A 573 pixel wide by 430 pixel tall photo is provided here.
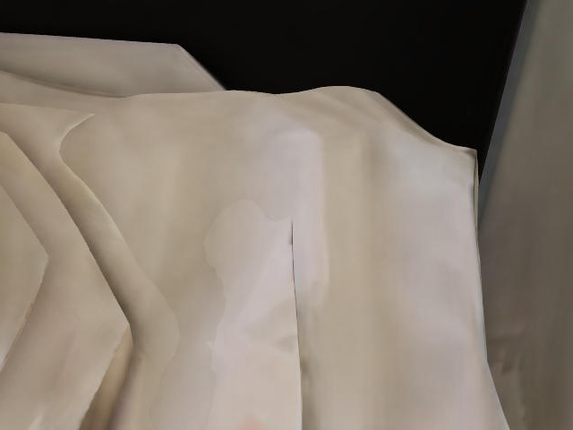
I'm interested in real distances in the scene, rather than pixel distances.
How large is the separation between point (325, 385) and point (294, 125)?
84 mm

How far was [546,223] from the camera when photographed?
0.252 metres

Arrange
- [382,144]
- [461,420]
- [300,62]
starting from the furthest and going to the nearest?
[300,62] → [382,144] → [461,420]

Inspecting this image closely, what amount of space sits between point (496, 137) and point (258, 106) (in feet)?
0.563

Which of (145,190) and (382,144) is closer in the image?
(382,144)

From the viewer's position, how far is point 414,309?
6.72 inches

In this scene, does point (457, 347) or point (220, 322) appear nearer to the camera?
point (457, 347)

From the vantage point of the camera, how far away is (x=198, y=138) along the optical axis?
0.221 m

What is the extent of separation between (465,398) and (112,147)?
5.75 inches

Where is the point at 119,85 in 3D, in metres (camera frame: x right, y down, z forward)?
(-0.076, -0.059, 0.283)

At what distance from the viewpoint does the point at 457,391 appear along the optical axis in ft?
0.545

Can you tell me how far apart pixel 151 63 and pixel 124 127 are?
0.069m

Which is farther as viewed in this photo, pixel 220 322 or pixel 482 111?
pixel 482 111

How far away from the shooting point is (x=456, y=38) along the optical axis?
0.338m

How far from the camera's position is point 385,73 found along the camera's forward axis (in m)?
0.324

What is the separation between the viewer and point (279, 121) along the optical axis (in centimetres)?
21.2

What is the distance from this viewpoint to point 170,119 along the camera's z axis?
0.229 metres

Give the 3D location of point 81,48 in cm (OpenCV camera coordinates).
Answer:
(-9.5, -7.7, 28.7)

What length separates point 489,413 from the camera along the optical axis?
166 mm

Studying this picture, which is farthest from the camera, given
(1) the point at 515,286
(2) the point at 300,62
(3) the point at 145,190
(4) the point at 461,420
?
(2) the point at 300,62

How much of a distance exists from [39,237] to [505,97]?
0.265 metres

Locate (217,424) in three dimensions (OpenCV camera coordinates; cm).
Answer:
(-2.0, 6.0, 17.9)

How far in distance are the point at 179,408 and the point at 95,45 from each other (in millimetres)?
181
